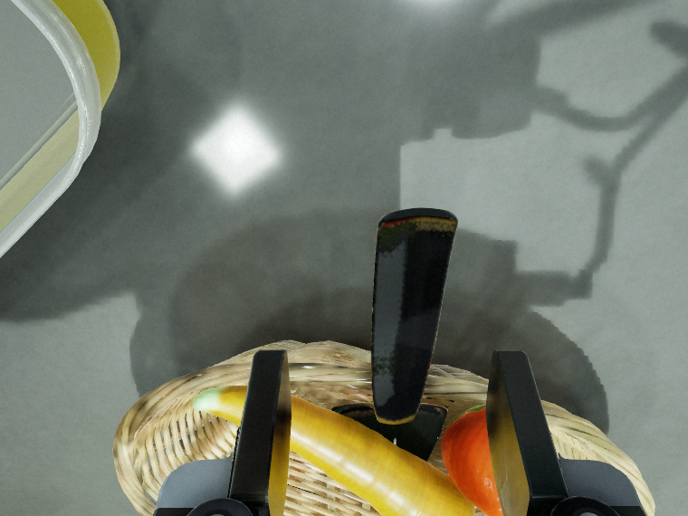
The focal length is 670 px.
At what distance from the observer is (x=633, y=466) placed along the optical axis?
0.258 m

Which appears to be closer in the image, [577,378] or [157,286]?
[157,286]

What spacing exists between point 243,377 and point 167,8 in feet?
0.423

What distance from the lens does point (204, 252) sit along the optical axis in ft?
0.921

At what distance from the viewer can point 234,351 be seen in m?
0.310

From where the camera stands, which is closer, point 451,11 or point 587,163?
point 451,11

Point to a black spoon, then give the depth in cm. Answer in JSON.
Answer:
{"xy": [406, 358], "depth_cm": 21.2}

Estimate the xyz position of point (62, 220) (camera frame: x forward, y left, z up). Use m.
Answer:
(0.274, 0.114, 0.015)

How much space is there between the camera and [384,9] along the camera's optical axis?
226mm

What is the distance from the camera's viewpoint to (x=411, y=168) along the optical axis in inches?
10.14

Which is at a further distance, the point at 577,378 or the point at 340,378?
the point at 577,378

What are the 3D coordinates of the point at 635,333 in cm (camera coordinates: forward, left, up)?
(29.9, -13.2, -3.4)

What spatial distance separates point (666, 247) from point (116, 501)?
0.311m

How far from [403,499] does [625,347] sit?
0.401ft

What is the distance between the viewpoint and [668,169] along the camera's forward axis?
0.255m

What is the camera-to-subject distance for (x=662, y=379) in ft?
1.030

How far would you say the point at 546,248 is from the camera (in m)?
0.276

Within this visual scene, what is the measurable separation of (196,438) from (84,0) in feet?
0.623
